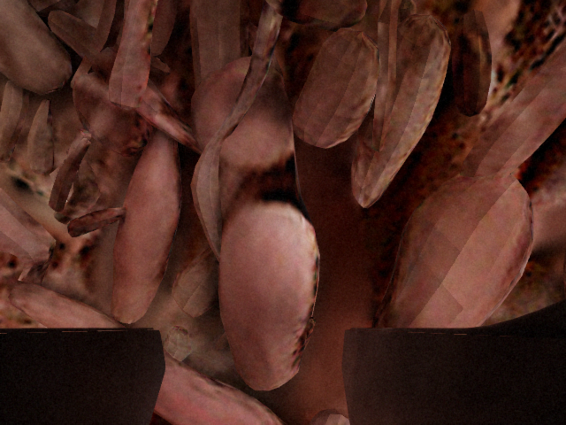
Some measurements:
Question: quick q: point (x=339, y=384) farther from cam than the root at (x=266, y=314)? Yes or no?
Answer: yes

Question: distance point (x=83, y=184) and the root at (x=266, y=314)
A rough figure will do.
Answer: 6 centimetres

Question: Where along the depth axis is point (x=256, y=377), counting from the camera? A rough figure will do.
Answer: 11 centimetres

Question: So is point (x=221, y=379) further from the camera than 9.2 centimetres, would you say? Yes or no?
Answer: yes

Question: does point (x=178, y=419) sit closer to the lens than point (x=386, y=36) does
Yes or no?
Answer: no

Question: What's the z-distance of point (x=535, y=222) from the camera? A rough figure will do.
Answer: 12 centimetres

